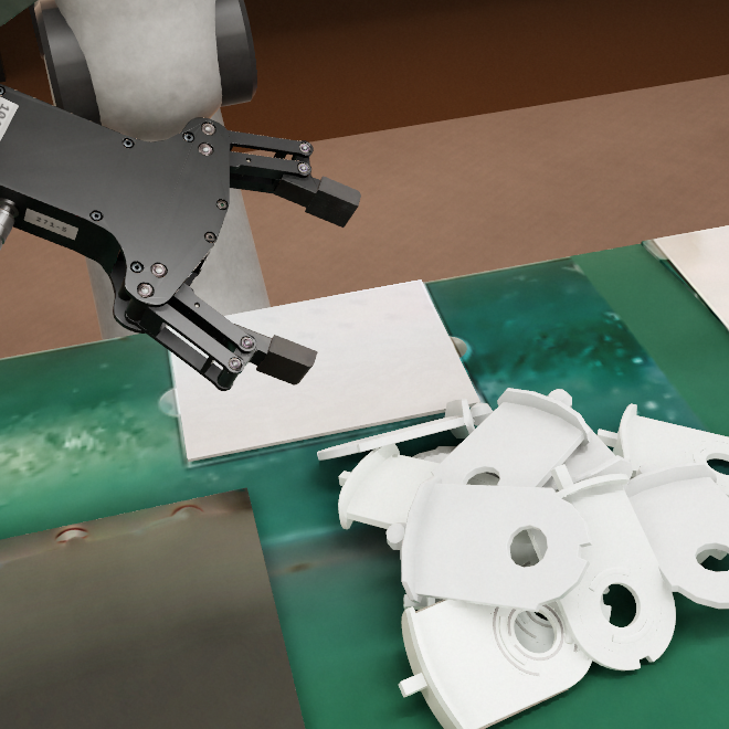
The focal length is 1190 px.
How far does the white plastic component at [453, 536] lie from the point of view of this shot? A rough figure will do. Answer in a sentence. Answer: The white plastic component at [453, 536] appears at a camera distance of 56 cm.
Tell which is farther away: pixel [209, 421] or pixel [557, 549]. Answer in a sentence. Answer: Of pixel [209, 421] and pixel [557, 549], the more distant from the viewpoint is pixel [209, 421].
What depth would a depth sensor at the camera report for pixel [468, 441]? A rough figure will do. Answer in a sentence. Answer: The estimated depth of pixel [468, 441] from the camera is 62 cm.
